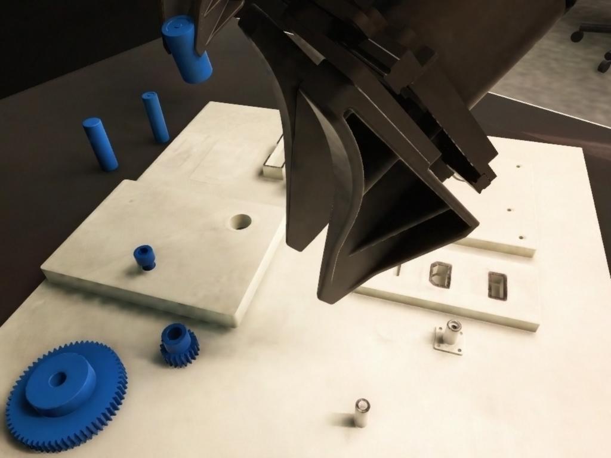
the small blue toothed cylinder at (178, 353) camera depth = 267 millimeters
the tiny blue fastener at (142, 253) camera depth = 310 millimeters
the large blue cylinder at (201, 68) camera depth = 469 millimeters
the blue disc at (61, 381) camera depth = 256 millimeters
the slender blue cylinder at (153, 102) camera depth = 432 millimeters
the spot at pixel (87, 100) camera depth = 540 millimeters
